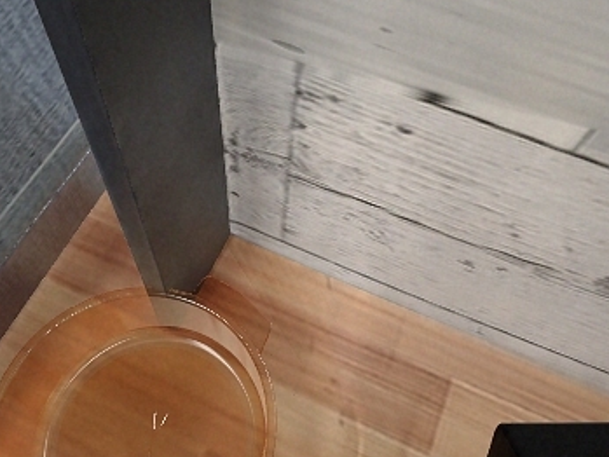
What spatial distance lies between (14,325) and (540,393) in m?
0.20

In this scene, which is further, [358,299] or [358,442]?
[358,299]

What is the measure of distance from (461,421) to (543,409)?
33 millimetres

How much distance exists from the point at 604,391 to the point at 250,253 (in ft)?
0.49

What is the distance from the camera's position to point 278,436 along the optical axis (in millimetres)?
215

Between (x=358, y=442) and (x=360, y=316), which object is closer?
(x=358, y=442)

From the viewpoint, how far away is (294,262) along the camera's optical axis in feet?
0.81

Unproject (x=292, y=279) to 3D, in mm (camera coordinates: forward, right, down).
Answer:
(243, -5, 21)

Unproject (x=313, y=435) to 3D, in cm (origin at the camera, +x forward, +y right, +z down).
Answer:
(21.6, 0.3, 7.6)

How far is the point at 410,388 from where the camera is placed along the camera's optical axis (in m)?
0.23

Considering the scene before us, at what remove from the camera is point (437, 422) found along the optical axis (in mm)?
221

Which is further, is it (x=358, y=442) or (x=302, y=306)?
(x=302, y=306)

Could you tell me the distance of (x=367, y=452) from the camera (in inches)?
8.46

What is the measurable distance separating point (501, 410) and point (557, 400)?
23 mm

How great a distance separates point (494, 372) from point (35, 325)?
180mm

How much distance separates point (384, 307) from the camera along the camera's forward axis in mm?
241

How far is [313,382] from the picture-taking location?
0.23 meters

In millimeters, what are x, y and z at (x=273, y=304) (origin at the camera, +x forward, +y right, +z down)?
(238, -13, 31)

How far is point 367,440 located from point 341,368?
1.07 inches

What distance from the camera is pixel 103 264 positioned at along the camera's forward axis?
24.1 cm

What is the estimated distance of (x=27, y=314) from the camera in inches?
9.03
